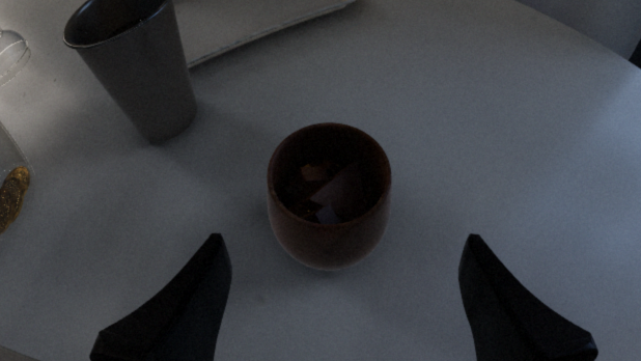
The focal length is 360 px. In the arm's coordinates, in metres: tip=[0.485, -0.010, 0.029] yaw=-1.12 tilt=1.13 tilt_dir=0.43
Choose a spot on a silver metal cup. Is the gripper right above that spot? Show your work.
Silver metal cup: at (121, 14)
Spot straight below the gripper: (340, 301)
Gap right in the image ≈ -0.185 m
Gap up in the image ≈ 0.189 m
Image right, in the arm's axes = (cos(yaw), sin(yaw)) = (cos(-1.12), sin(-1.12)) = (0.436, -0.900)
Image up, in the arm's axes = (-sin(yaw), cos(yaw)) = (0.900, 0.436)
Move = gap right · image right + gap up · image up = -0.185 · (0.436, -0.900) + 0.189 · (0.900, 0.436) = (0.089, 0.249) m
New position = tip + move = (0.485, -0.010) + (0.089, 0.249) = (0.574, 0.239) m
Length of the move = √(0.089² + 0.249²) = 0.264 m
Lined up (within 0.02 m)? 0.264 ≥ 0.02, so no
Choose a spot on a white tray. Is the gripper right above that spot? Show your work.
White tray: at (244, 0)
Spot straight below the gripper: (340, 301)
Gap right in the image ≈ -0.126 m
Gap up in the image ≈ 0.346 m
Image right, in the arm's axes = (cos(yaw), sin(yaw)) = (cos(-1.12), sin(-1.12)) = (0.436, -0.900)
Image up, in the arm's axes = (-sin(yaw), cos(yaw)) = (0.900, 0.436)
Move = gap right · image right + gap up · image up = -0.126 · (0.436, -0.900) + 0.346 · (0.900, 0.436) = (0.256, 0.264) m
New position = tip + move = (0.485, -0.010) + (0.256, 0.264) = (0.741, 0.254) m
Length of the move = √(0.256² + 0.264²) = 0.368 m
Lined up (within 0.02 m)? 0.368 ≥ 0.02, so no
